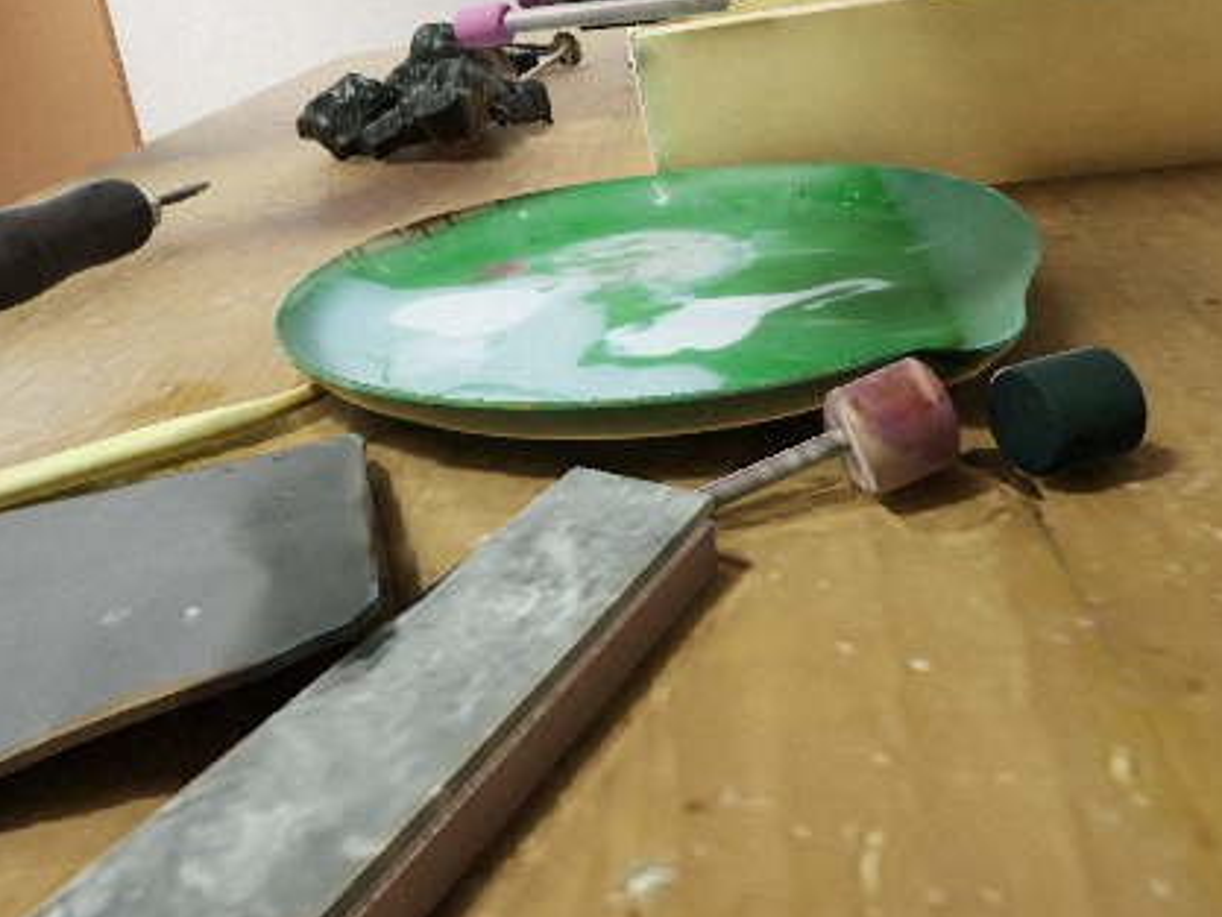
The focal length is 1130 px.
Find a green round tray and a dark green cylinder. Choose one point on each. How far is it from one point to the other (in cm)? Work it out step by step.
Green round tray: pixel (795, 288), depth ≈ 18.9 cm
Dark green cylinder: pixel (1097, 391), depth ≈ 11.8 cm
Gap across the image ≈ 1.9 cm
Depth gap = 18.9 - 11.8 = 7.1 cm
Straight-line distance = sqrt(gap across the image^2 + depth gap^2) = sqrt(1.9^2 + 7.1^2) = 7.3 cm
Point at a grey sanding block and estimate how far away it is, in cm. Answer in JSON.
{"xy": [291, 836], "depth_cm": 8.0}
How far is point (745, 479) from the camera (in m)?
0.124
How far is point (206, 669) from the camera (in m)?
0.098
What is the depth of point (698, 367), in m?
0.163
